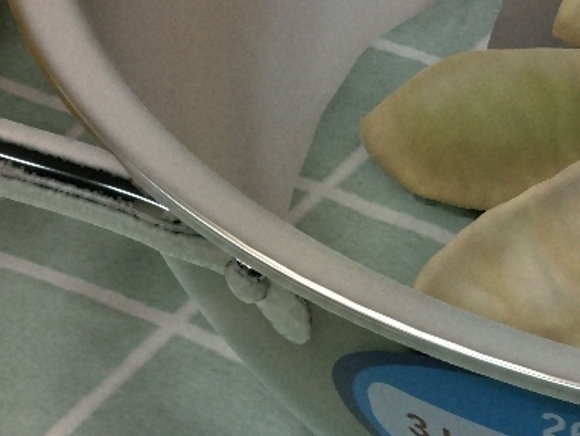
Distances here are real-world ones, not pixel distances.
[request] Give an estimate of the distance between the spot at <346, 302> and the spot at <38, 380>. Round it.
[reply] 11 centimeters
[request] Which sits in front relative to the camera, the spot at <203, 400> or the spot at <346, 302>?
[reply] The spot at <346, 302>
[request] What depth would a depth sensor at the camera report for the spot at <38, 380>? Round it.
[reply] 44 centimeters
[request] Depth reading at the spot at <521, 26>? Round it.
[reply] 50 centimeters
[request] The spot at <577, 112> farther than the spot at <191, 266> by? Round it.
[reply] 8 centimeters
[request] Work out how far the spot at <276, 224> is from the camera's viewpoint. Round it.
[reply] 35 centimeters
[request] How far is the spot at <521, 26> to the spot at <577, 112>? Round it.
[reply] 5 centimeters
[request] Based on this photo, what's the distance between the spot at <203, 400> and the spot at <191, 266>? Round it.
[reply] 5 centimeters
